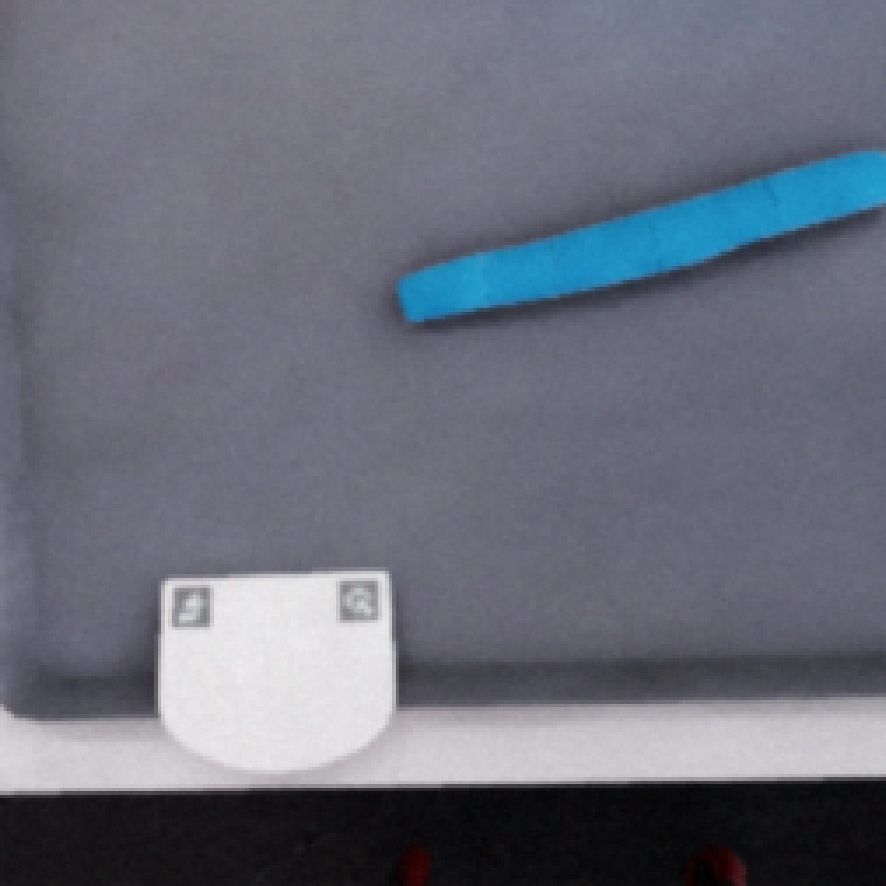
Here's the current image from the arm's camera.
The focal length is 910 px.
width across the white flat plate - 12.0 centimeters.
